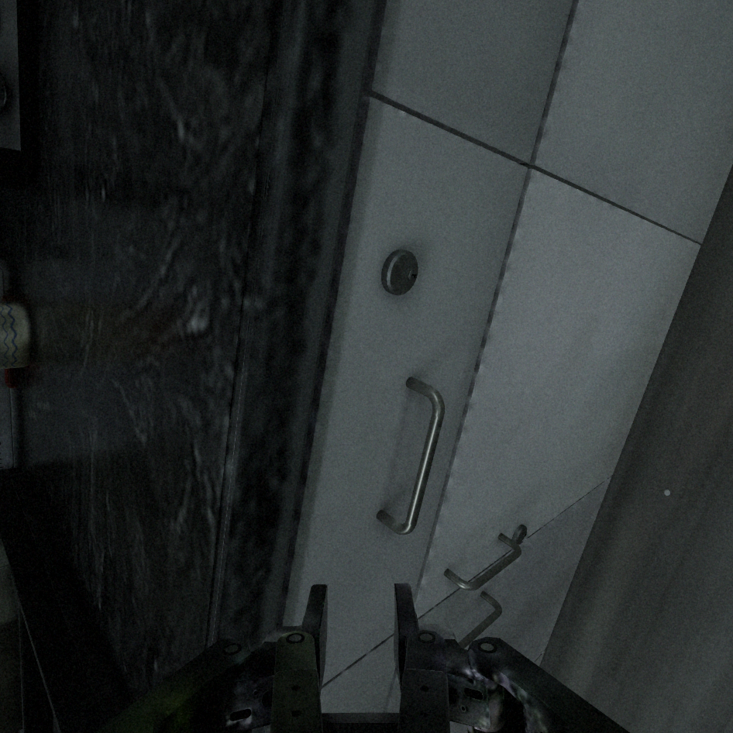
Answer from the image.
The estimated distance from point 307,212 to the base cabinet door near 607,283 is 40 centimeters.
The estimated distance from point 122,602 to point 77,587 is 13 centimeters.
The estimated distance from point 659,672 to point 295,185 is 113 centimeters.
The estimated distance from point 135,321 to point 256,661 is 21 centimeters.
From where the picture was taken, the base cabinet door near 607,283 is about 49 centimeters away.
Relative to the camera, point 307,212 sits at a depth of 20 centimeters.
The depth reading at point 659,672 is 90 centimeters.
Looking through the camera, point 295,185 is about 19 centimeters away.
